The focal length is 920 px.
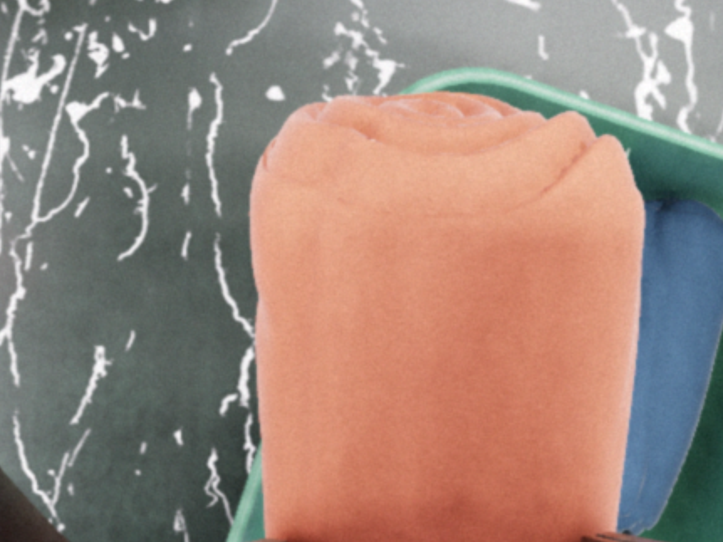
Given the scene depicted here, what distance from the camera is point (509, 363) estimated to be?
0.10 m

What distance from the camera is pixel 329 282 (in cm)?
9.6

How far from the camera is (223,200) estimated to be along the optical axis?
0.31 meters

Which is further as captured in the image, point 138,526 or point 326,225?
point 138,526

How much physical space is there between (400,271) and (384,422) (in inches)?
0.66

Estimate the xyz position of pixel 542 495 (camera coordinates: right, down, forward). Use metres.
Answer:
(0.020, 0.025, 0.101)

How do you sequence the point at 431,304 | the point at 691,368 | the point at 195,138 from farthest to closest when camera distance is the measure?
the point at 195,138, the point at 691,368, the point at 431,304

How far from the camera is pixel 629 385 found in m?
0.11

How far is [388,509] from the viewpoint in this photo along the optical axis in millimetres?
99

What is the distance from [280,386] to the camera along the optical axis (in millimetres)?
104

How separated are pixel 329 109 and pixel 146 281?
21.2 cm

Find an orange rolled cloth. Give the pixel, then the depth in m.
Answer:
(465, 336), 0.093 m

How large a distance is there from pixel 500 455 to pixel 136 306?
0.23 metres

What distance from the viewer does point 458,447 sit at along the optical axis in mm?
97

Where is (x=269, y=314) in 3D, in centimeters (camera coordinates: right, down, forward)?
(-1.1, 0.5, 10.6)

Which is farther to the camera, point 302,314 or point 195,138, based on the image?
point 195,138

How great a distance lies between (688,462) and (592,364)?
200 millimetres

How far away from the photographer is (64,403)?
31.2 cm
